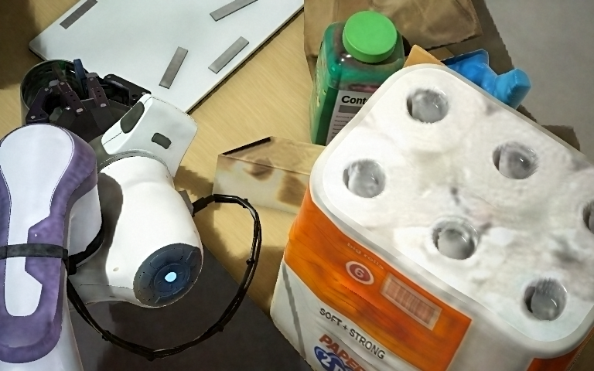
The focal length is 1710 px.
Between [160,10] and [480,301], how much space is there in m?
0.668

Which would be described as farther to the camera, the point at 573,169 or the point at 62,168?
the point at 573,169

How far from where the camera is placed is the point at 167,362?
1842 millimetres

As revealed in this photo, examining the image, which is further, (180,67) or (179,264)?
(180,67)

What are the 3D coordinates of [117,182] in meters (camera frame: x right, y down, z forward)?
(-0.166, -0.003, 1.584)

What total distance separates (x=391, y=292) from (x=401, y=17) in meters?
0.419

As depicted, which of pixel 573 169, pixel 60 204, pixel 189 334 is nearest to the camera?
pixel 60 204

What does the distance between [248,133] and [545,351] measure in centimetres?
56.2

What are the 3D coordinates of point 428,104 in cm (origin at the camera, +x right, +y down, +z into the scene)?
(13.4, -8.2, 174.5)

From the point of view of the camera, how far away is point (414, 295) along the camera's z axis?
1.644 metres

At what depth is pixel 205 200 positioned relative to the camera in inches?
68.48

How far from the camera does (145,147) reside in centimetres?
162.0

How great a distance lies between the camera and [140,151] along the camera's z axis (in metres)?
1.617

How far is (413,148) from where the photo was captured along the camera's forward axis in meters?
1.698

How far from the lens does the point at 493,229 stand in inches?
65.21

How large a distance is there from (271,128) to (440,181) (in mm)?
401

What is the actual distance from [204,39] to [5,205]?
670mm

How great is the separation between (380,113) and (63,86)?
0.327m

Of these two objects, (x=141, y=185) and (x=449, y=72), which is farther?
(x=449, y=72)

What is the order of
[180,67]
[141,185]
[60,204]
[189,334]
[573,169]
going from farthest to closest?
[180,67] → [189,334] → [573,169] → [141,185] → [60,204]

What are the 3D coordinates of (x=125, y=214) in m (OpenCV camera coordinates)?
(-0.155, 0.026, 1.547)

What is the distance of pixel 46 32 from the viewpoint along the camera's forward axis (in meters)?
2.050

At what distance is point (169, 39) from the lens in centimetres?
206.9
